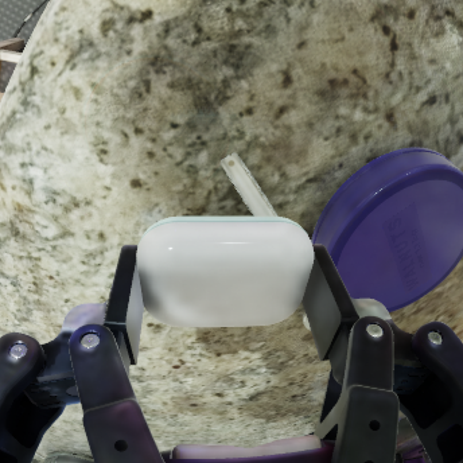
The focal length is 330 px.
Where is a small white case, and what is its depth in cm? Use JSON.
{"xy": [229, 292], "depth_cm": 10.2}
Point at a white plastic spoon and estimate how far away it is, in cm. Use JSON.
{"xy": [230, 167], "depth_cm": 15.6}
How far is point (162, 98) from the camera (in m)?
0.141
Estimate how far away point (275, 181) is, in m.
0.163
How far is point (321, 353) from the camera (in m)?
0.091
